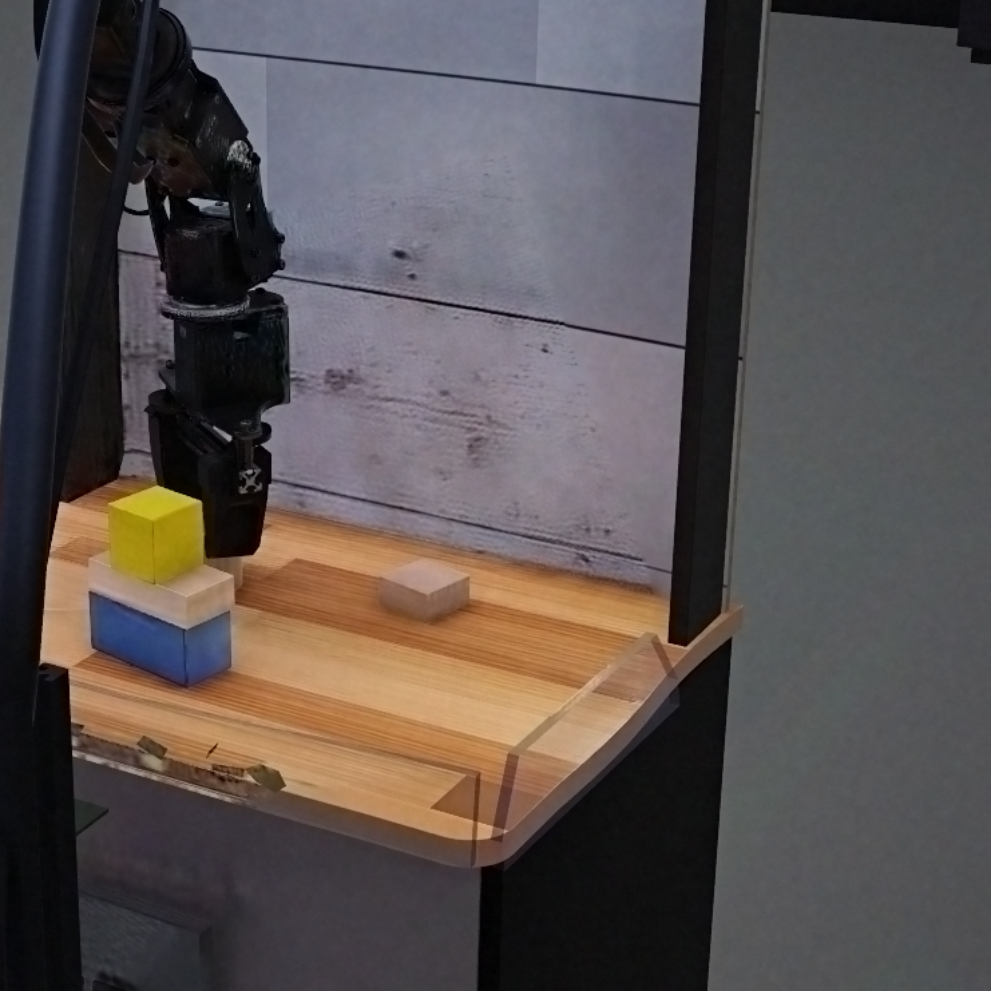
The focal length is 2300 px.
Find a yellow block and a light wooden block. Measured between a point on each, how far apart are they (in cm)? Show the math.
Yellow block: at (157, 543), depth ≈ 95.6 cm
Light wooden block: at (193, 594), depth ≈ 95.6 cm
Difference across the image ≈ 2.6 cm
Depth difference = 95.6 - 95.6 = 0.0 cm
Total distance = sqrt(difference across the image^2 + depth difference^2) = sqrt(2.6^2 + 0.0^2) = 2.6 cm
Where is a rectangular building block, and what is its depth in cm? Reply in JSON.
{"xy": [117, 629], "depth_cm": 99.1}
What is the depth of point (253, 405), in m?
1.026
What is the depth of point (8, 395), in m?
0.479
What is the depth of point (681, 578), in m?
0.999
